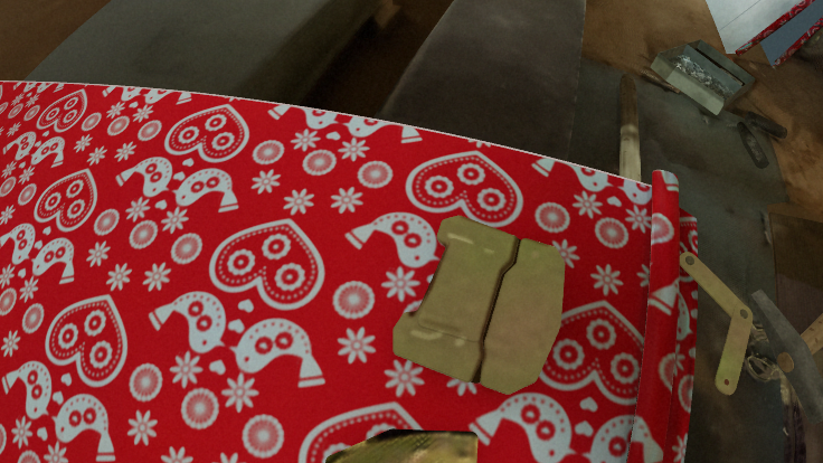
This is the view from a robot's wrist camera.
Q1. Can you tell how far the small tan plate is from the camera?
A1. Approximately 20.5 cm.

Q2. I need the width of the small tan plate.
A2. Approximately 6.4 cm.

